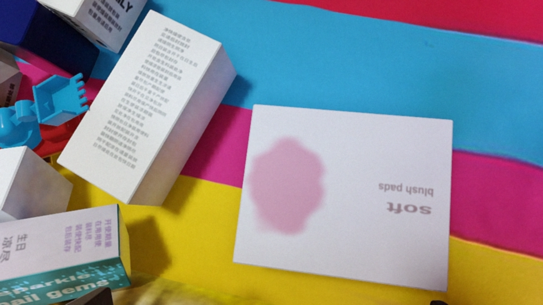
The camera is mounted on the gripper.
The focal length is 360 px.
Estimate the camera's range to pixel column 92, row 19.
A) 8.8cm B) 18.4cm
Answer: B
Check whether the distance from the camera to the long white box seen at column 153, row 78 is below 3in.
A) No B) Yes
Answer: A
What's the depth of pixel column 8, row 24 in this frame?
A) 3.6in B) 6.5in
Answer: B
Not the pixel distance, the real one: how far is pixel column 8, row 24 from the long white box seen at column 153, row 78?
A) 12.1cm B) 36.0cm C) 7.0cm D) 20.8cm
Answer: C
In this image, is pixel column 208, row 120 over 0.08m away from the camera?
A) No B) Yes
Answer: B
